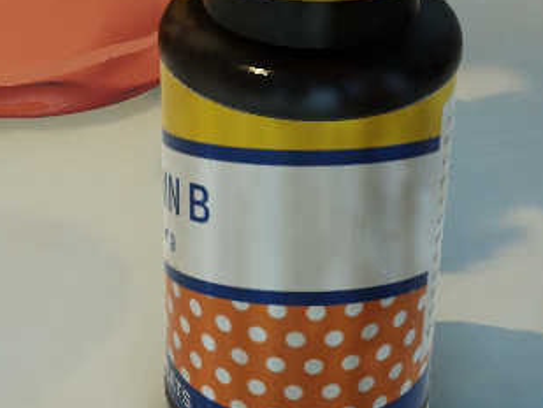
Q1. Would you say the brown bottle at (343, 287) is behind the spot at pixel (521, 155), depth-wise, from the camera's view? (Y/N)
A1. N

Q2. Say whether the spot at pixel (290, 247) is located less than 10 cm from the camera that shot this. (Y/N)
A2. N

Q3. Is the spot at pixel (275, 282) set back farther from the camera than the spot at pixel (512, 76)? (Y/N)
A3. N

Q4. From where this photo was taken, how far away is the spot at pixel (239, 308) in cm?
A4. 24.3

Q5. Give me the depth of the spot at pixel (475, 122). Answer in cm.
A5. 37.1

